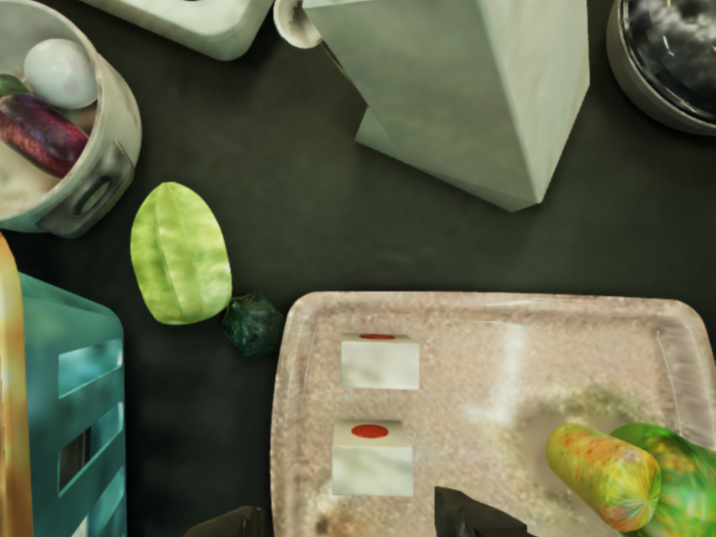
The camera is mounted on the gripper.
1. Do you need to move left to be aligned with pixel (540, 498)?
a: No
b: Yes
a
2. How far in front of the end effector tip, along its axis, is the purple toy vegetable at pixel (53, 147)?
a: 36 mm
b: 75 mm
b
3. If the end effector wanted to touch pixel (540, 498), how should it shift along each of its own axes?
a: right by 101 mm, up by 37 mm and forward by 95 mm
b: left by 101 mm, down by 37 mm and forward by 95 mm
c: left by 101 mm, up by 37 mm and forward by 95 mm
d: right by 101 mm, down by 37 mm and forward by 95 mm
d
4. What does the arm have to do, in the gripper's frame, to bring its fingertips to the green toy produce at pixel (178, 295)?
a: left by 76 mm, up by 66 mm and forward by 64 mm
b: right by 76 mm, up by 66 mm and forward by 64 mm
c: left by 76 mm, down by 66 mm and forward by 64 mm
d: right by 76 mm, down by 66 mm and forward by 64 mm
a
